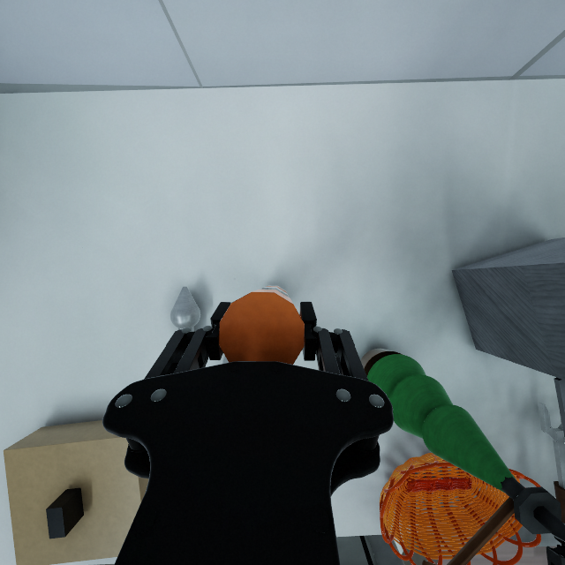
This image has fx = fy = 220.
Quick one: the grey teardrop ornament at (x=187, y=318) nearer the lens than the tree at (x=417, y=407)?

Nope

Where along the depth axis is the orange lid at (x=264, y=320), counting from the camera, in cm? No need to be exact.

11 cm

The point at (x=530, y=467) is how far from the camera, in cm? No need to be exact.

28 cm

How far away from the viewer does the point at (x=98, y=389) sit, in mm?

280 mm

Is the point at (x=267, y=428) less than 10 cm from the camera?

Yep

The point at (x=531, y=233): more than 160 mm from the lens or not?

Yep

